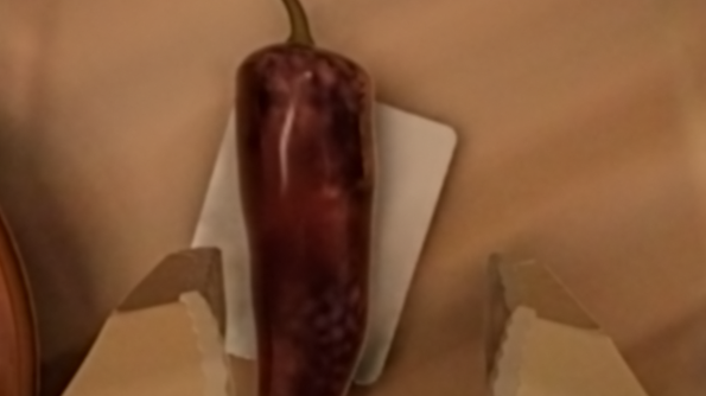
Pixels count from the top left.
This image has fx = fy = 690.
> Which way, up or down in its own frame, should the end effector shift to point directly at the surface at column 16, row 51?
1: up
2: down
1
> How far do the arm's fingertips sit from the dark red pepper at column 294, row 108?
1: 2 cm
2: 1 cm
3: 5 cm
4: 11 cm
3
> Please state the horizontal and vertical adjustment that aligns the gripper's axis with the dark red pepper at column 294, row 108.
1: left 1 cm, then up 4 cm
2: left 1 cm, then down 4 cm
1
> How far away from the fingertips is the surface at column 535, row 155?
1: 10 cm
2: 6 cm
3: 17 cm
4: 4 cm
1
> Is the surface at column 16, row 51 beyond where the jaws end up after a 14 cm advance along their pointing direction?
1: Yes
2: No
2
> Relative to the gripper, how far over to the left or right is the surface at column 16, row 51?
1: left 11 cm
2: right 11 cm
1
